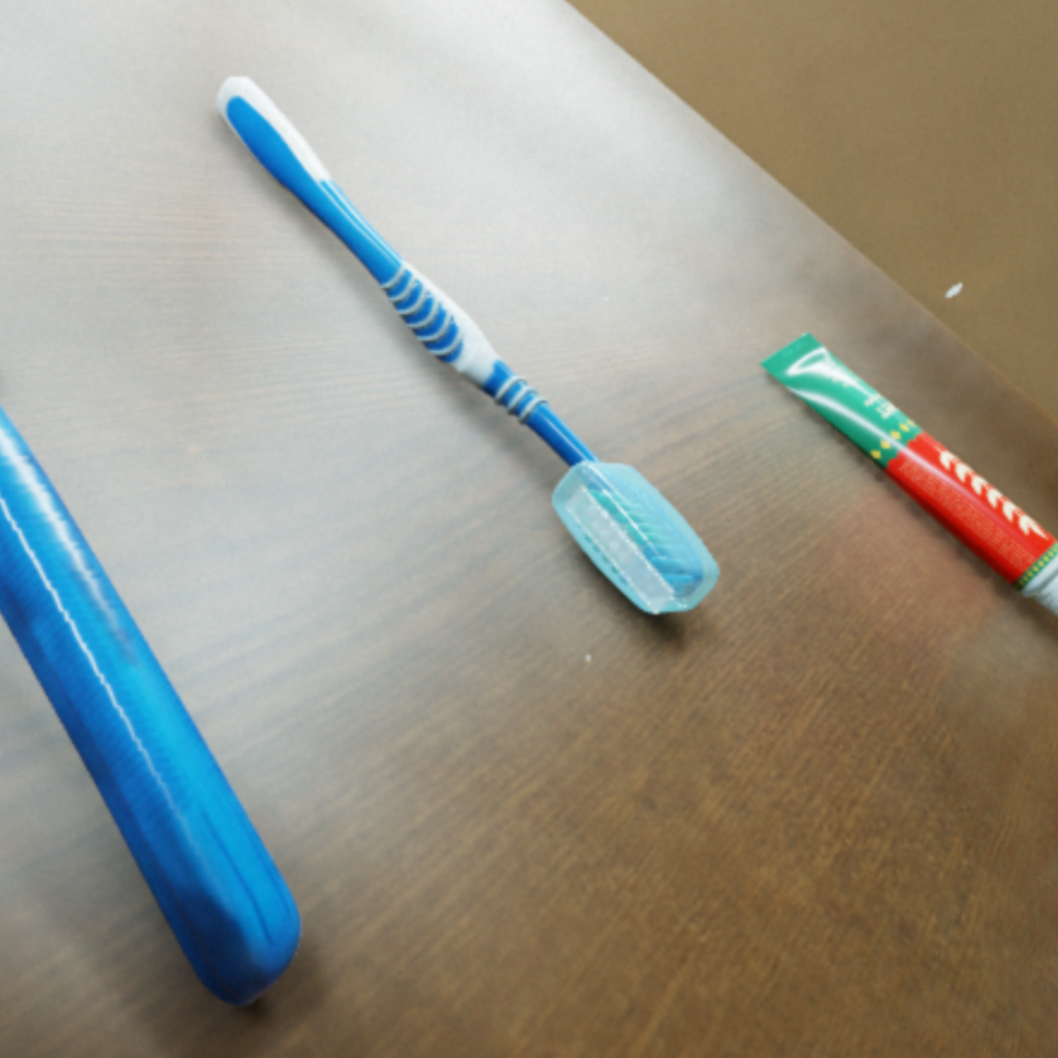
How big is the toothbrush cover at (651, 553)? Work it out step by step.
Physical size ≈ 3.9 cm
Edges: (568, 470), (700, 602)
Size in the image = sqrt((700 - 568)^2 + (602 - 470)^2) = 187 px
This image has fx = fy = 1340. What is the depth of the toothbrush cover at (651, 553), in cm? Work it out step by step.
Depth = focal length * physical size / size in the image = 1340 * 3.9 / 187 = 27.9 cm
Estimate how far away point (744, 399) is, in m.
0.447
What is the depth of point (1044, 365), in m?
0.832
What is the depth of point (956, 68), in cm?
82.4
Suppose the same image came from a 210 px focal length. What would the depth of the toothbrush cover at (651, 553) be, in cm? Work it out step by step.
Depth = focal length * physical size / size in the image = 210 * 3.9 / 187 = 4.4 cm
